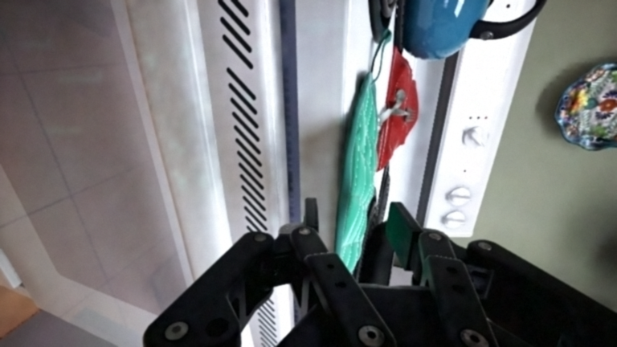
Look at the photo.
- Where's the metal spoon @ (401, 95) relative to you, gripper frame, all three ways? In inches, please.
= right 5.5 / up 2.0 / forward 13.9
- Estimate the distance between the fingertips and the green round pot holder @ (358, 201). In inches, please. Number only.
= 1.6
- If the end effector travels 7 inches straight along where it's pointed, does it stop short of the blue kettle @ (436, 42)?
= yes
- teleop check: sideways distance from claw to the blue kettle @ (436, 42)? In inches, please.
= right 6.7
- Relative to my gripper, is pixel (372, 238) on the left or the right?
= right
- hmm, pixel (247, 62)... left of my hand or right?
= left
